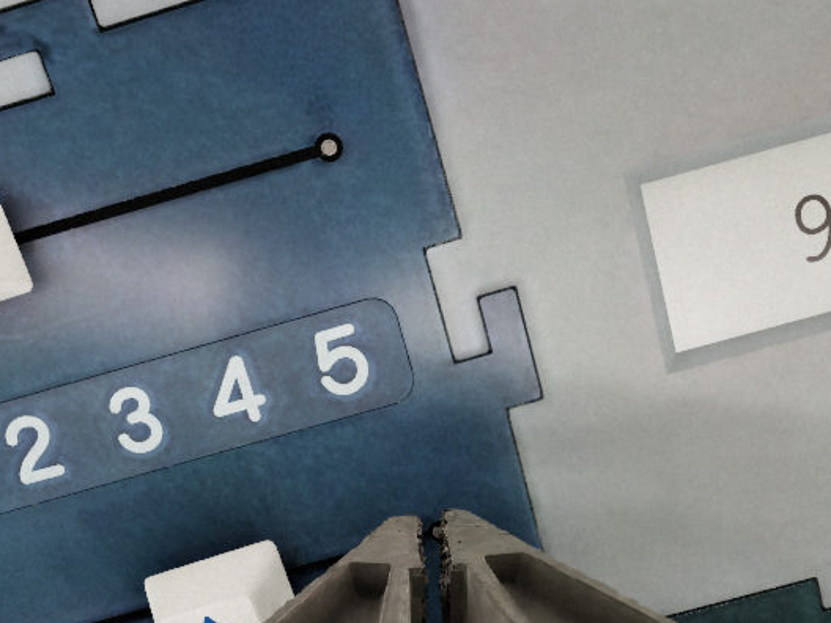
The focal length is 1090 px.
(1) What vertical correction in the tool frame aligns the tool tip with pixel <709, 221>?
A) 1.5 in down B) 1.5 in up
Solution: B
(2) How far ahead, along the approach direction, is pixel <709, 221> from the gripper fingers?
A) 0.7 in B) 1.2 in
Solution: B
(3) Looking through the wrist camera, do I go up or down to face pixel <177, 121> head-on?
A) up B) down
Solution: A
(4) Project the fingertip-to-pixel <177, 121> vector onto the approach axis: how long is it?
A) 0.4 in B) 1.3 in C) 0.2 in D) 0.7 in
Solution: B
(5) Is pixel <177, 121> left or right of the gripper, and by how much?
A) 1.3 in to the left B) 1.3 in to the right
Solution: A
(6) Is pixel <709, 221> on the left or right of the gripper as seen in the photo?
A) left B) right
Solution: B
